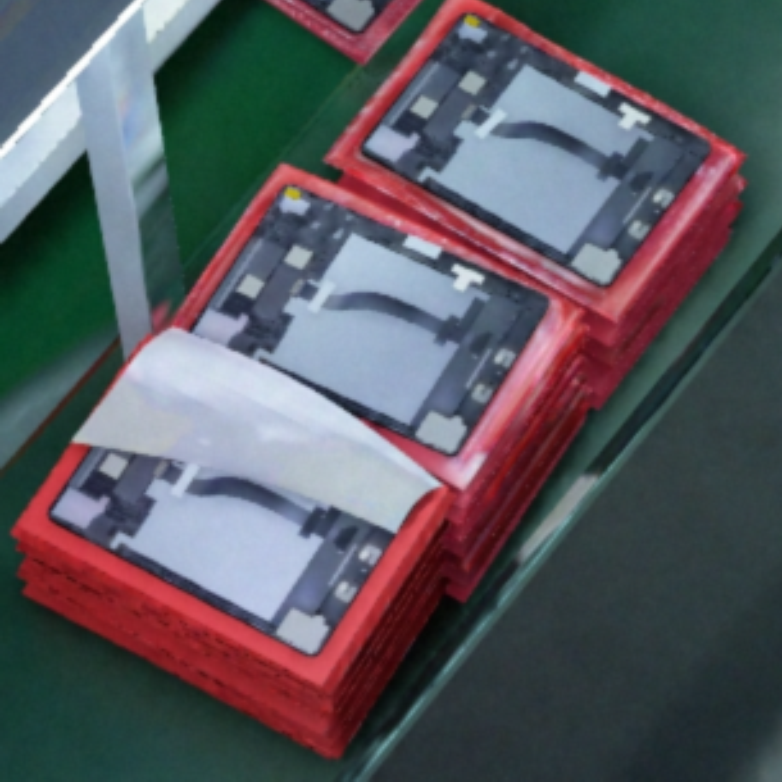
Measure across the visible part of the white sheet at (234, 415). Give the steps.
Real span ≈ 25.8 cm
Edge pixels: (115, 382), (424, 469)
Apparent span = √((424 - 115)² + (469 - 382)²) = 321 px
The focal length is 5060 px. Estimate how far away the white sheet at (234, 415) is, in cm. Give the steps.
Depth = focal length · real span / apparent span = 5060 · 25.8 / 321 = 406.7 cm
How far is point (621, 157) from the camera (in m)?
4.23
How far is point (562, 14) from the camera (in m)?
4.40
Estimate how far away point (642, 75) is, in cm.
437.7
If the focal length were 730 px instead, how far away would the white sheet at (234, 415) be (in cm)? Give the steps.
Depth = focal length · real span / apparent span = 730 · 25.8 / 321 = 58.7 cm
